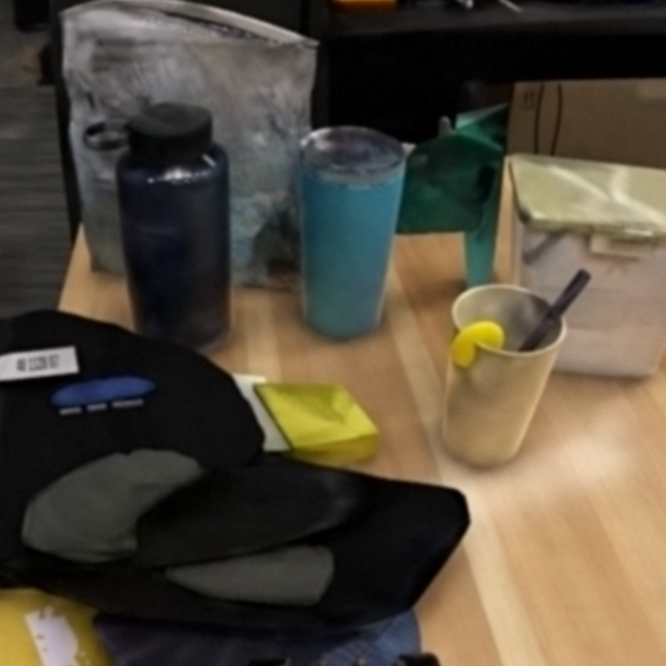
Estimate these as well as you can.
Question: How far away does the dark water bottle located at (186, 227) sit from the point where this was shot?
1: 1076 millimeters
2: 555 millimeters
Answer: 2

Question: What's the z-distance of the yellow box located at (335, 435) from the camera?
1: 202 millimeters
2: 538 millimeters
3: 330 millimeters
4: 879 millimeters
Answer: 2

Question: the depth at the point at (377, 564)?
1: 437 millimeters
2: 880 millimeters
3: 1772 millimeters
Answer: 1

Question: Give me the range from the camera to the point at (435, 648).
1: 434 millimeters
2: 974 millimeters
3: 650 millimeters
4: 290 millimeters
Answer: 1

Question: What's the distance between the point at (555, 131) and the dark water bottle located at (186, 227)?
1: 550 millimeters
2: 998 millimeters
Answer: 2

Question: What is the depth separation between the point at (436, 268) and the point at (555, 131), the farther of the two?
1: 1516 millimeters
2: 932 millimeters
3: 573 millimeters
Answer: 3

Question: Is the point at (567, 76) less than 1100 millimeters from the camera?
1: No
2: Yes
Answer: 1

